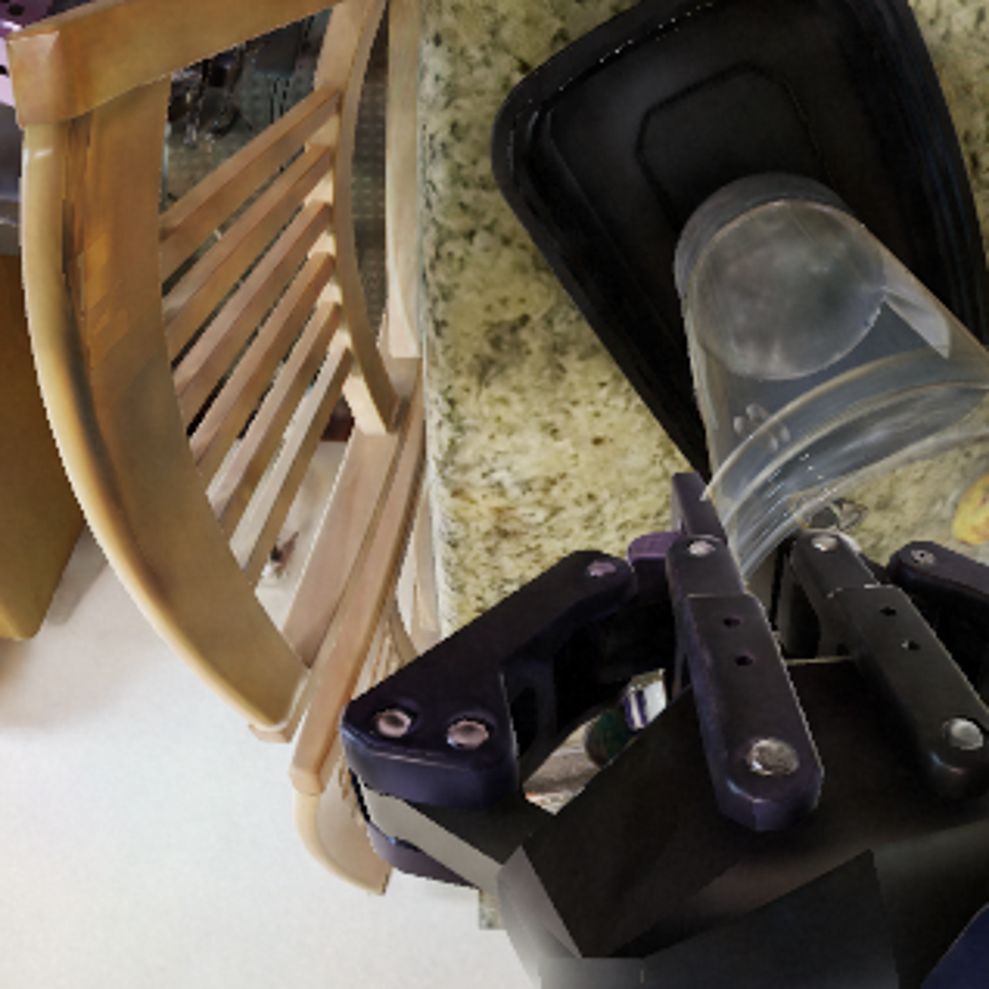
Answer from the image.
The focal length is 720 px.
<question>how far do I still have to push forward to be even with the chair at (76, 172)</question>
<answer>4.5 cm</answer>
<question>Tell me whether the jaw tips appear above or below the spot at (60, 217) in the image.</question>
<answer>Below</answer>
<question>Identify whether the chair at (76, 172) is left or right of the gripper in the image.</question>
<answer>Left</answer>
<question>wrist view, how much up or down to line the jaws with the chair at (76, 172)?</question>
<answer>9.6 cm up</answer>
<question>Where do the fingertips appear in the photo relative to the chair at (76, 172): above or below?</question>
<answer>Below</answer>
